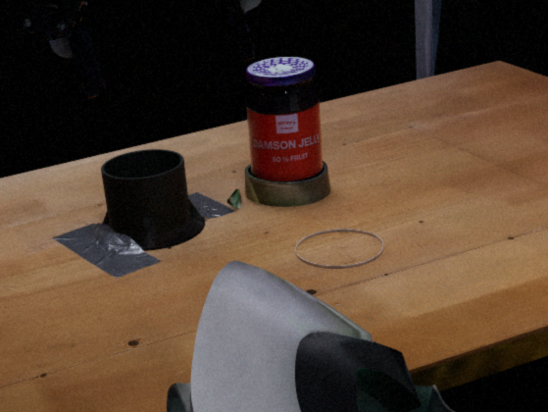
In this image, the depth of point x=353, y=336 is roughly 55.9 cm.
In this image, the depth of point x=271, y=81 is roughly 110.4 cm.
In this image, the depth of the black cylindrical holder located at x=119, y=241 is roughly 108.5 cm.
